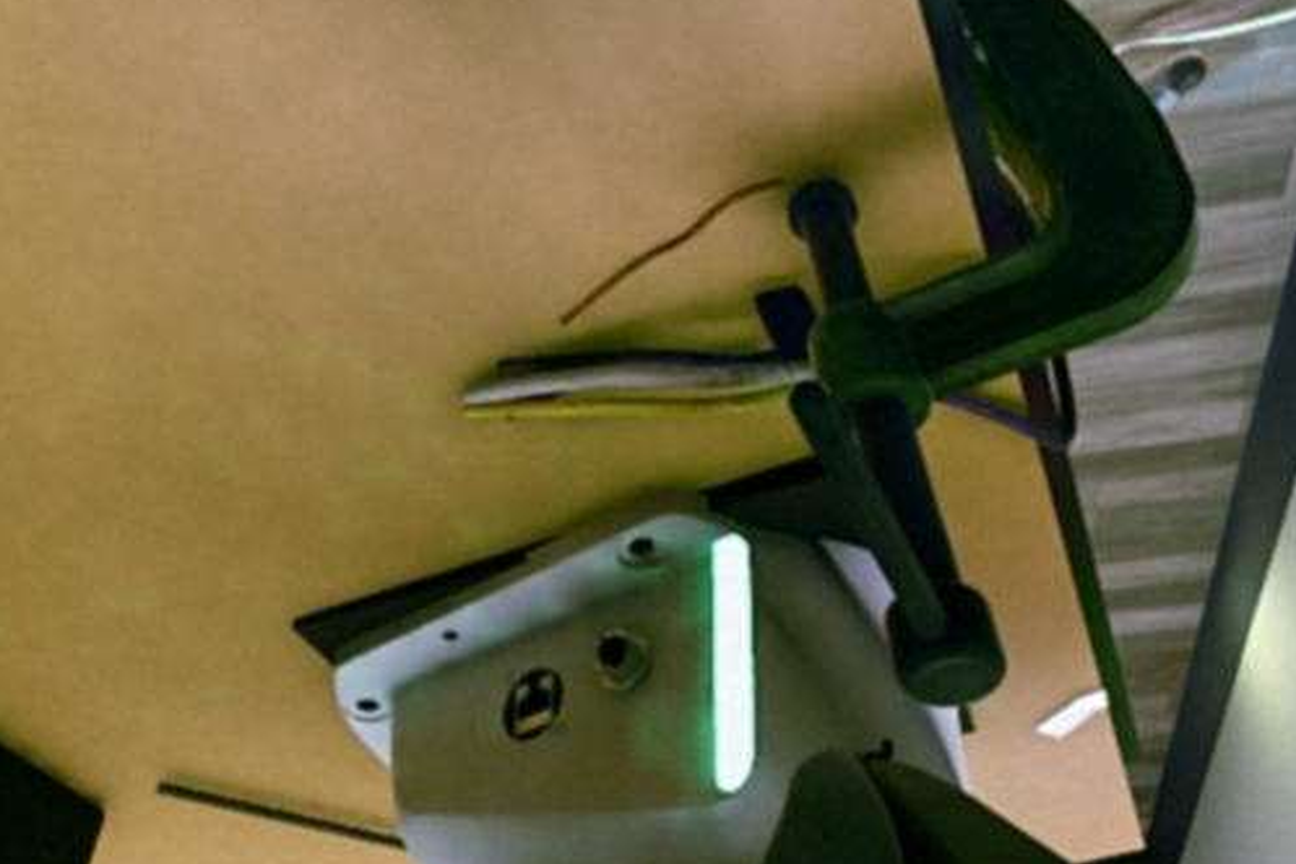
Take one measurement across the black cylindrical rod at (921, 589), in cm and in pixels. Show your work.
True size ≈ 5.9 cm
Opposite edges: (852, 411), (967, 705)
Size in pixels = √((967 - 852)² + (705 - 411)²) = 316 px
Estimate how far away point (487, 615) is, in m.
0.37
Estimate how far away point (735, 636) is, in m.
0.32
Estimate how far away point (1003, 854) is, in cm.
11.0
